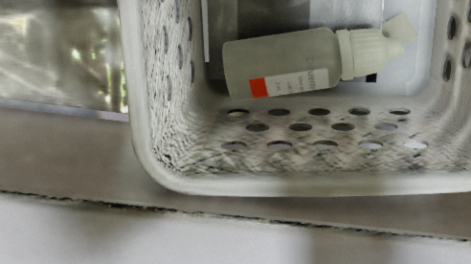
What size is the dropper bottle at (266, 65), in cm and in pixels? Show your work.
Real size ≈ 4.3 cm
Edge pixels: (225, 72), (340, 55)
Size in the image = √((340 − 225)² + (72 − 55)²) = 116 px
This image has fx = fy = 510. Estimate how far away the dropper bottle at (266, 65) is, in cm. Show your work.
Distance from the camera = focal length × real size ÷ size in the image = 510 × 4.3 ÷ 116 = 18.9 cm
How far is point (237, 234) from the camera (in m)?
0.158
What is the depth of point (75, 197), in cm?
15.5
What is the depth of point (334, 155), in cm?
17.6
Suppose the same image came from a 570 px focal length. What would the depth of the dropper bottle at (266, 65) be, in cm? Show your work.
Distance from the camera = focal length × real size ÷ size in the image = 570 × 4.3 ÷ 116 = 21.1 cm
